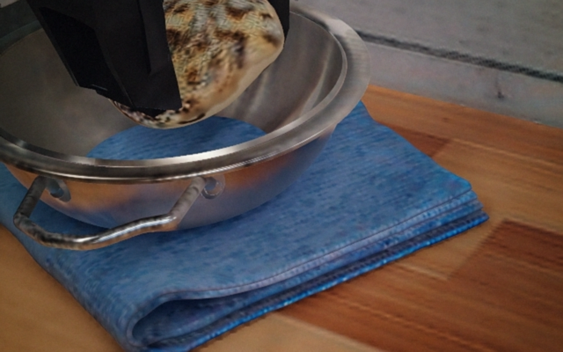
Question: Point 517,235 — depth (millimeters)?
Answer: Approx. 306 mm

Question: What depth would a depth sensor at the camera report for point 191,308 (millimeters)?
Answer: Approx. 282 mm

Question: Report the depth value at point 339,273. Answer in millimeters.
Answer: Approx. 294 mm

